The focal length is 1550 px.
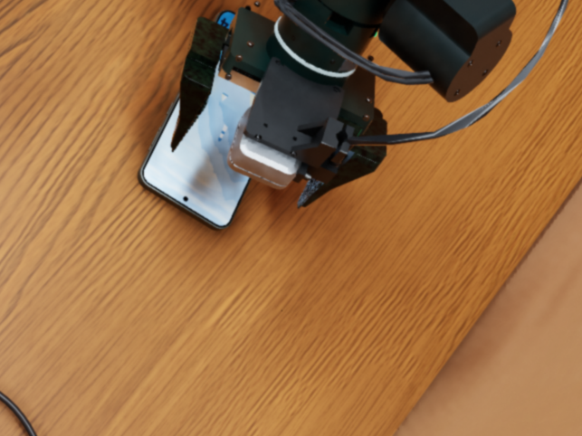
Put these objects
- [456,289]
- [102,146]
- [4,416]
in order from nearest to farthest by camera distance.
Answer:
1. [4,416]
2. [102,146]
3. [456,289]

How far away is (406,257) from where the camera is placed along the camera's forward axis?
1167 millimetres

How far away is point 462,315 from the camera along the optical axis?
117.6 centimetres

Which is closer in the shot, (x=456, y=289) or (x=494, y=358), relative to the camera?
(x=494, y=358)

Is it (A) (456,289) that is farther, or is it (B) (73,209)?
(A) (456,289)

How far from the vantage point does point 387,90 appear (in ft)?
3.936

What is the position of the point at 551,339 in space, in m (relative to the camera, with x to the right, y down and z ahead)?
(0.175, 0.082, 1.036)

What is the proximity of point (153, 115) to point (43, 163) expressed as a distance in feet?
0.302

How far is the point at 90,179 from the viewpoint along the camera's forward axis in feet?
3.500

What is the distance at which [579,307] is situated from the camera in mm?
1044

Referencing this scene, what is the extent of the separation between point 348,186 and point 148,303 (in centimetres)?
19.0

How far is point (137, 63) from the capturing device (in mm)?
1107

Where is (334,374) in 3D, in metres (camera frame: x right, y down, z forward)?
(0.031, 0.113, 1.113)

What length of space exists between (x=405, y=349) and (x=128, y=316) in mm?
218

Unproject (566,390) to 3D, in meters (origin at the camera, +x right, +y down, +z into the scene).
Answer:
(0.169, 0.106, 0.948)

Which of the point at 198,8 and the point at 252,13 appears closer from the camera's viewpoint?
the point at 252,13

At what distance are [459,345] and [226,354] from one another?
0.198m

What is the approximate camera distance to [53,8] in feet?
3.572

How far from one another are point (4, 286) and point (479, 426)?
32.5 centimetres

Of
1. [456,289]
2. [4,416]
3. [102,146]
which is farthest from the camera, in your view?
[456,289]

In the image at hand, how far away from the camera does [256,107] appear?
0.941m

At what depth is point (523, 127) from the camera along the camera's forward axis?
4.103 feet

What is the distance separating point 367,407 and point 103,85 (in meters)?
0.299
